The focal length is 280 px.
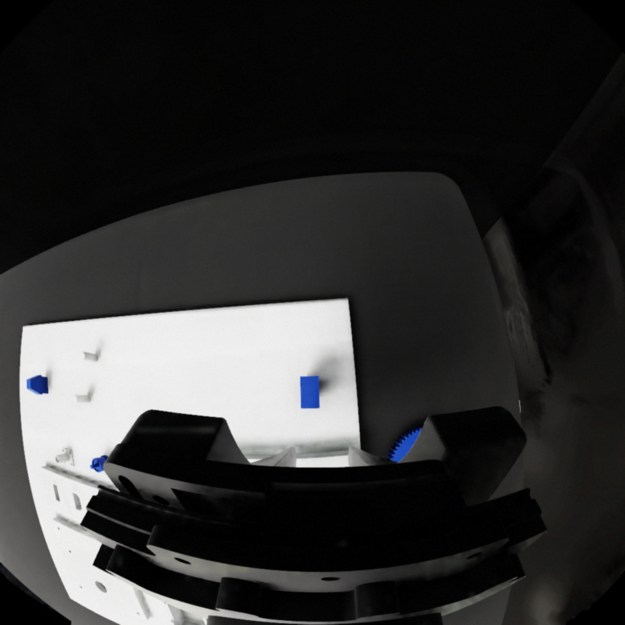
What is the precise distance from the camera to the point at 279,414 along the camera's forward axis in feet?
0.624

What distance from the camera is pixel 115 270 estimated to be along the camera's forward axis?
22.9cm

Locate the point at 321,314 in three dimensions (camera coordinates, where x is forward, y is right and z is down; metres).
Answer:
(0.207, 0.007, 0.001)

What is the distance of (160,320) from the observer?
209mm

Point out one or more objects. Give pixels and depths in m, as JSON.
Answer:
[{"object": "small blue block", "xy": [306, 386], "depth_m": 0.170}]

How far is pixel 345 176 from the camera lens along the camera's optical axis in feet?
0.807

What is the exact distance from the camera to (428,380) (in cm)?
20.0

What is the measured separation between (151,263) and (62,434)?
204mm

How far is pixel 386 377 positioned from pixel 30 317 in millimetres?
407

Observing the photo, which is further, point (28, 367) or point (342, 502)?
point (28, 367)

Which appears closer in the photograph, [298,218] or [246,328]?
[246,328]

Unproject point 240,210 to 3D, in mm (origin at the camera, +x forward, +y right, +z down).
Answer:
(239, -66, -94)

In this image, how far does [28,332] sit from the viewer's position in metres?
0.209

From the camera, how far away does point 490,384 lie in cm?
19.6

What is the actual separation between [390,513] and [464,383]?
0.203m

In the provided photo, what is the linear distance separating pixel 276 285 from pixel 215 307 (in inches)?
2.10

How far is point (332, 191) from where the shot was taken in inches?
9.50

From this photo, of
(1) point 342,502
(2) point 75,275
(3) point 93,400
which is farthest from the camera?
(2) point 75,275
